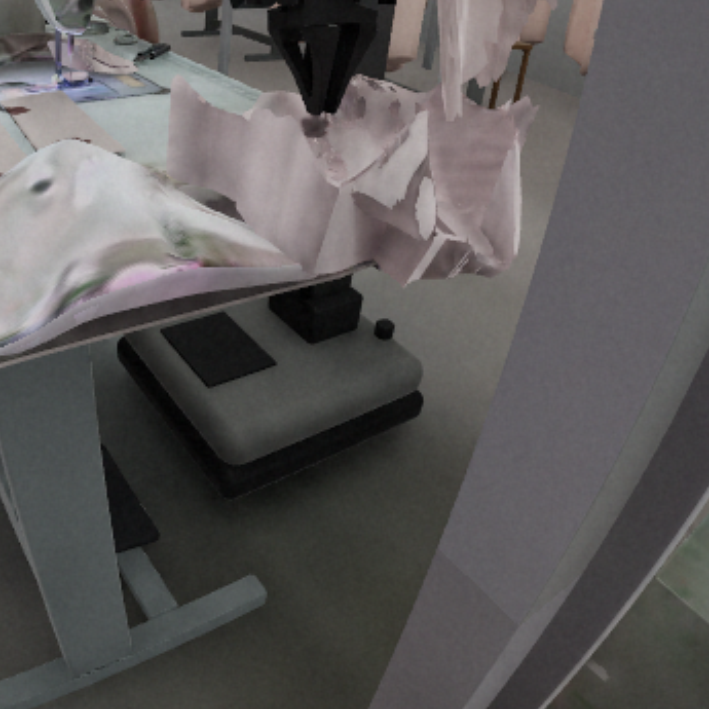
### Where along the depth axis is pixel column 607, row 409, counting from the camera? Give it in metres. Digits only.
0.161

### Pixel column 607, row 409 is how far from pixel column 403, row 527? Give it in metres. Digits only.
1.123

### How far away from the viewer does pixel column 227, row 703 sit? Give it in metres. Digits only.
0.895

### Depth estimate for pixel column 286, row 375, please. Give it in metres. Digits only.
1.237

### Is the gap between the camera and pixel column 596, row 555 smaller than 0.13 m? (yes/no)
no

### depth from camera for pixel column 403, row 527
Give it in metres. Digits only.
1.239

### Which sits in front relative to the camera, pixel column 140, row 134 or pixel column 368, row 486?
pixel column 140, row 134

